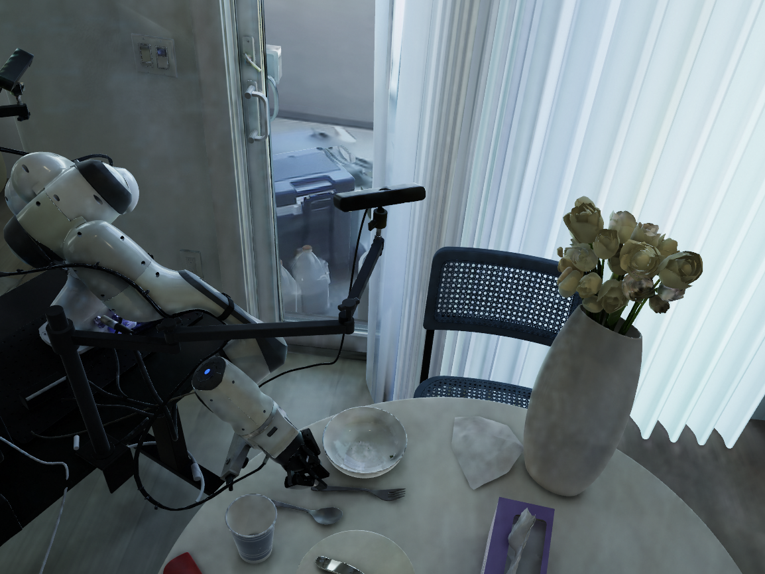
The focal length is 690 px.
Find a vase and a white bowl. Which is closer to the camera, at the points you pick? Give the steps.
Vase: at (565, 430), depth ≈ 131.3 cm
White bowl: at (376, 435), depth ≈ 151.7 cm
Compare the depths: 131.3 < 151.7
Answer: vase
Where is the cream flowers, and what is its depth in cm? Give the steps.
Location: (656, 251)
Edge pixels: (569, 233), (668, 302)
Apparent size = √((668 - 569)² + (302 - 233)²) = 121 px
Real size ≈ 18.6 cm
Distance = focal length · real size / apparent size = 690 · 18.6 / 121 = 106.1 cm
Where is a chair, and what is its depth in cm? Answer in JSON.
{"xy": [543, 267], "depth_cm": 192.1}
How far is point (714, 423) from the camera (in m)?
2.541
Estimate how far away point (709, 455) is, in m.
2.608
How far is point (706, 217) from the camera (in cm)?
199.6
